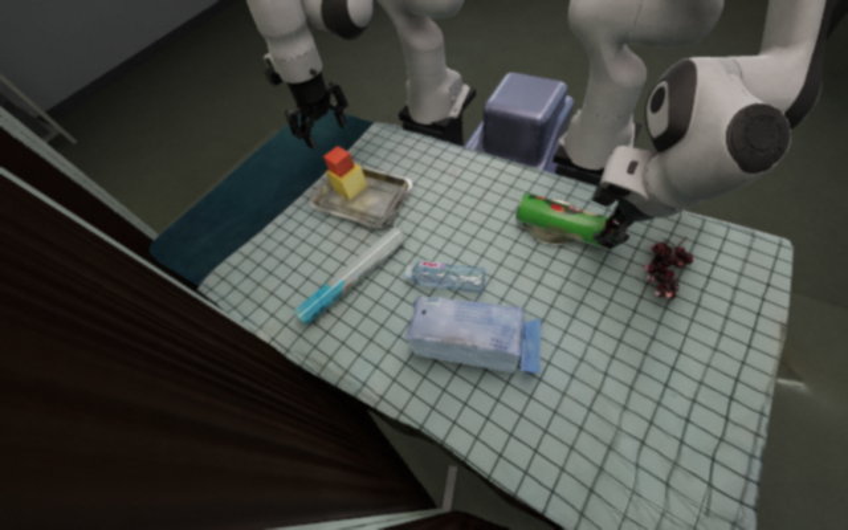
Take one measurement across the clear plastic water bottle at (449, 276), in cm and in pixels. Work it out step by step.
Physical size ≈ 15.7 cm
Edge pixels: (412, 272), (484, 280)
Size in the image = √((484 − 412)² + (280 − 272)²) = 72 px
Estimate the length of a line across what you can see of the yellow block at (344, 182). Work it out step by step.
Physical size ≈ 9.3 cm
Edge pixels: (332, 187), (364, 175)
Size in the image = √((364 − 332)² + (187 − 175)²) = 34 px
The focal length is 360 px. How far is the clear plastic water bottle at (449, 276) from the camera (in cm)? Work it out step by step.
Distance from the camera = focal length × physical size ÷ size in the image = 360 × 15.7 ÷ 72 = 78.5 cm
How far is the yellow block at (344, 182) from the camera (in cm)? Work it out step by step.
Distance from the camera = focal length × physical size ÷ size in the image = 360 × 9.3 ÷ 34 = 98.5 cm
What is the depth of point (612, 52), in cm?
71.9
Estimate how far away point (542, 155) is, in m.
1.17
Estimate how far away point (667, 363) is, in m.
0.67
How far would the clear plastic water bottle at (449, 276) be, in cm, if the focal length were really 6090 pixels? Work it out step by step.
Distance from the camera = focal length × physical size ÷ size in the image = 6090 × 15.7 ÷ 72 = 1328.0 cm
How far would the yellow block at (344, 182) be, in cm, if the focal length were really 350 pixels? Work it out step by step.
Distance from the camera = focal length × physical size ÷ size in the image = 350 × 9.3 ÷ 34 = 95.7 cm
